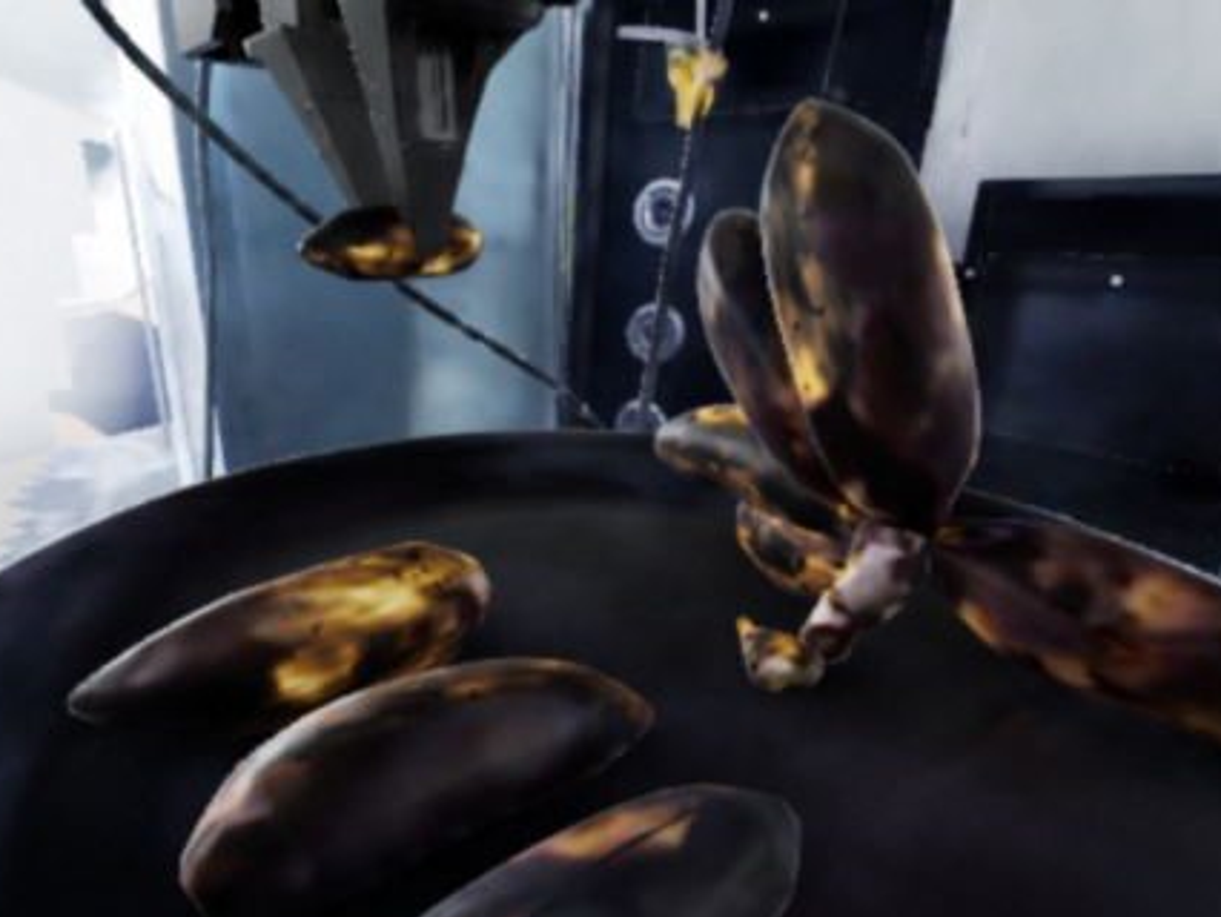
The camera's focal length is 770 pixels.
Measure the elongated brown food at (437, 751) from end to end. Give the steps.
Actual span ≈ 7.1 cm
Edge pixels: (180, 876), (598, 673)
Span in the image = sqrt((598 - 180)^2 + (876 - 673)^2) = 465 px
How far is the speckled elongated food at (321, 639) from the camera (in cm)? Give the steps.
Actual span ≈ 8.2 cm
Edge pixels: (83, 719), (489, 583)
Span in the image = sqrt((489 - 83)^2 + (719 - 583)^2) = 428 px
Depth = focal length * actual span / span in the image = 770 * 8.2 / 428 = 14.8 cm
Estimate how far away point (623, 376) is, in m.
1.288
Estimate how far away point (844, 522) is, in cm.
17.4
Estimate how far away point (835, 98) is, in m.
1.037
